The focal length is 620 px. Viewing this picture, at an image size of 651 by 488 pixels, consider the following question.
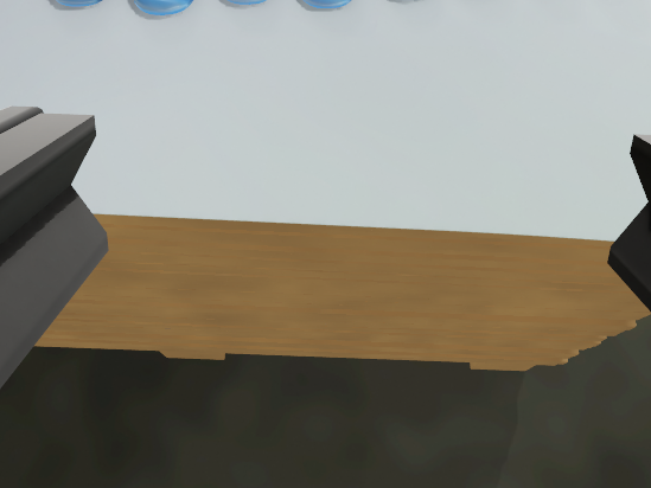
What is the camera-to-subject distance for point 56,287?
3.22 inches

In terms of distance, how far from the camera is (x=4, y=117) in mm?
83

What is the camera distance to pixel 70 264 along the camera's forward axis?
0.086 meters

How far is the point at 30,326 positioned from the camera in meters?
0.075

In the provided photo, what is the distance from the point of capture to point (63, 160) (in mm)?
81

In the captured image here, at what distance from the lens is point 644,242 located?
0.296ft

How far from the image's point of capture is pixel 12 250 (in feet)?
0.253
